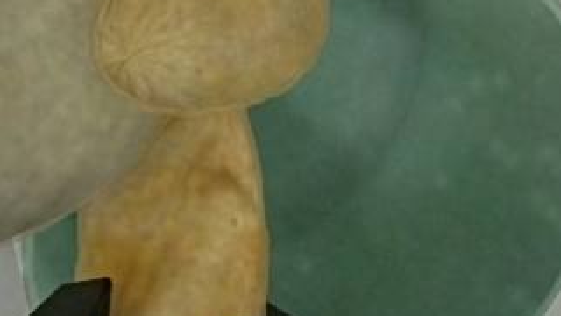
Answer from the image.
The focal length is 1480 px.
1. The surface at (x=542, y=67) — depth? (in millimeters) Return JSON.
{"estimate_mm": 332}
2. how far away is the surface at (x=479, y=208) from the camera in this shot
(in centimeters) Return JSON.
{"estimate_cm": 36.4}
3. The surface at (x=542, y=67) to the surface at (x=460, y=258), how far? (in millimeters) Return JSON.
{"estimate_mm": 57}
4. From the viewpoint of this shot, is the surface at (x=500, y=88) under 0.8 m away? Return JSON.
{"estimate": true}
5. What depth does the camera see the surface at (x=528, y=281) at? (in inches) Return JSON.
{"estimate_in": 13.5}
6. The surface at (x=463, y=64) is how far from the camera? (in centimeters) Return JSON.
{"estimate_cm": 37.1}
